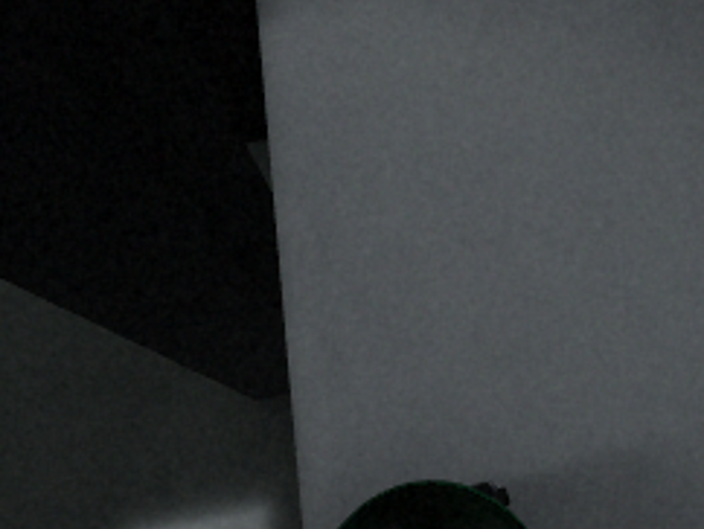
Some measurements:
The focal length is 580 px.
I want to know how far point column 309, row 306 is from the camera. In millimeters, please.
Around 195mm

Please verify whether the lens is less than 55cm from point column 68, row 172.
Yes

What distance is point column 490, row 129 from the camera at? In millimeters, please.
Around 208mm

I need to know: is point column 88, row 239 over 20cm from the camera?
Yes

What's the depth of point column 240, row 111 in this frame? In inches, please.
Around 42.1in

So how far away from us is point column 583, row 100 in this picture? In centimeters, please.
Around 20.7cm

